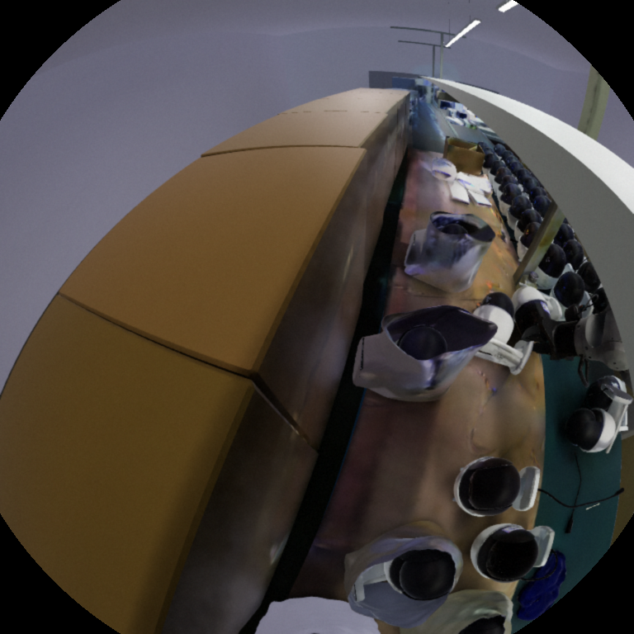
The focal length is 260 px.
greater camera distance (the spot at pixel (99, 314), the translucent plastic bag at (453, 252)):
translucent plastic bag at (453, 252)
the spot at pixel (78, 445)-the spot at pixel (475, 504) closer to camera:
spot at pixel (78, 445)
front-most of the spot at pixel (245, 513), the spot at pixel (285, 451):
spot at pixel (245, 513)
